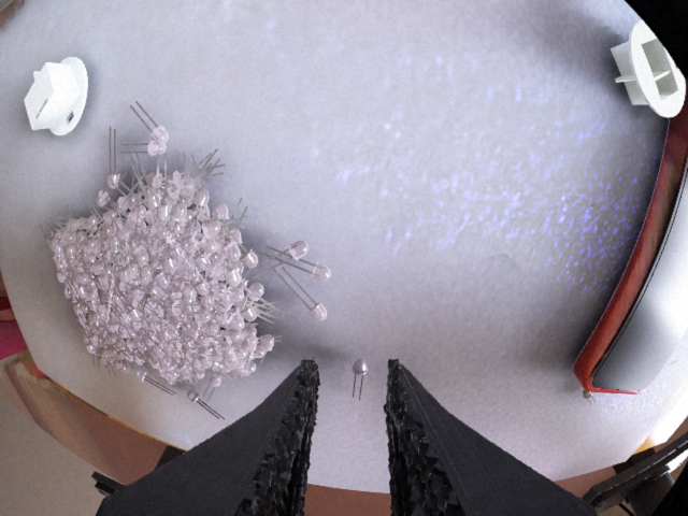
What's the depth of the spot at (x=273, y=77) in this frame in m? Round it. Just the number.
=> 0.07
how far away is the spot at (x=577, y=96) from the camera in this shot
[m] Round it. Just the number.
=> 0.07
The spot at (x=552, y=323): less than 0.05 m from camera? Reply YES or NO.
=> NO
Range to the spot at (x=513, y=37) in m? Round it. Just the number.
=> 0.06
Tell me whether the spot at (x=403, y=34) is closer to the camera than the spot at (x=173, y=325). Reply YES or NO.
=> YES
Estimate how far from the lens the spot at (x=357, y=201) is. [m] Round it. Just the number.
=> 0.09
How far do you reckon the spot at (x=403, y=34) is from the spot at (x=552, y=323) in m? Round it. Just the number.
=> 0.11
